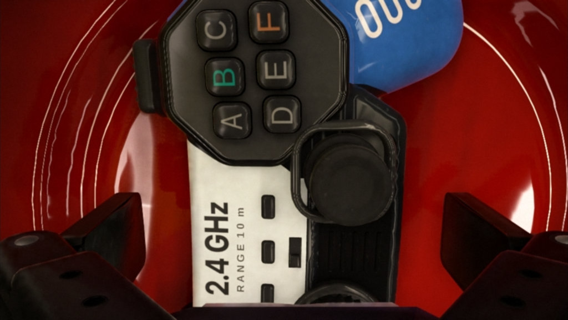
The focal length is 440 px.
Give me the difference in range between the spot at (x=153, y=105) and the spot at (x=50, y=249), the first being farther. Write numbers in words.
four centimetres
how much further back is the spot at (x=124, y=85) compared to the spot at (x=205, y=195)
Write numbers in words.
three centimetres
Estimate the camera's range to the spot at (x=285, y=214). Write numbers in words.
twelve centimetres
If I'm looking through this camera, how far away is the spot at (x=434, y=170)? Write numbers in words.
fifteen centimetres
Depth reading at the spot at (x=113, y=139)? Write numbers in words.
fifteen centimetres
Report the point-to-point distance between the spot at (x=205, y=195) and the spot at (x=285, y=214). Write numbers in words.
two centimetres
